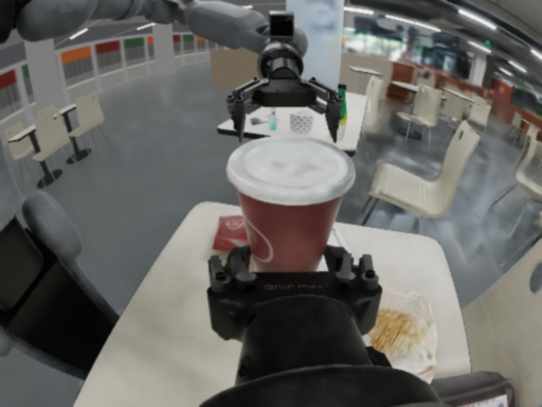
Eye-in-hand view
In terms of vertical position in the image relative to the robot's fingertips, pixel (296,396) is further down.
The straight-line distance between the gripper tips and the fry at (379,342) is 19.5 cm.
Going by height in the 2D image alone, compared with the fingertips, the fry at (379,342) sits lower.
